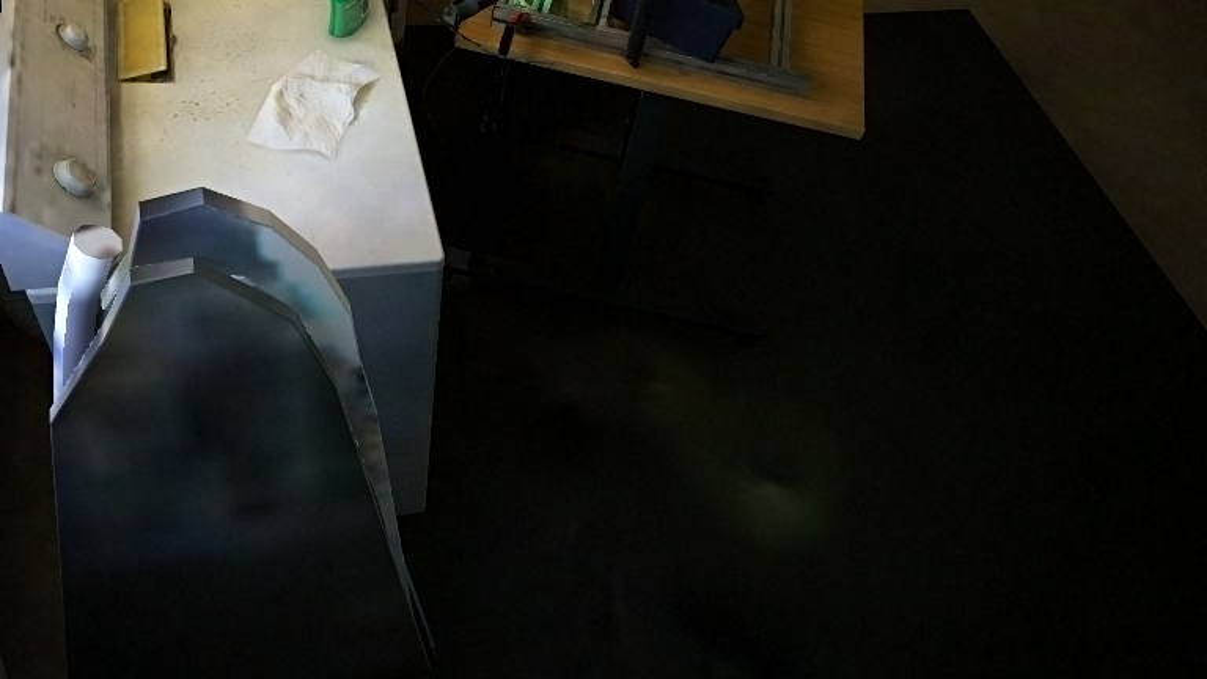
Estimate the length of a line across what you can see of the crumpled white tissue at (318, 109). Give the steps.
Physical size ≈ 16.1 cm
Edge pixels: (273, 84), (347, 125)
Apparent size = √((347 - 273)² + (125 - 84)²) = 85 px
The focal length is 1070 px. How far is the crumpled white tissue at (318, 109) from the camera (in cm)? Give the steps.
Depth = focal length · physical size / apparent size = 1070 · 16.1 / 85 = 202.7 cm
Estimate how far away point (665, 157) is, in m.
3.290
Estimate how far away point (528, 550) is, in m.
2.535
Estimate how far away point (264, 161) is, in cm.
184.9
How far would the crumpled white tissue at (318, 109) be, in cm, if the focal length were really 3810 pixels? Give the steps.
Depth = focal length · physical size / apparent size = 3810 · 16.1 / 85 = 721.7 cm
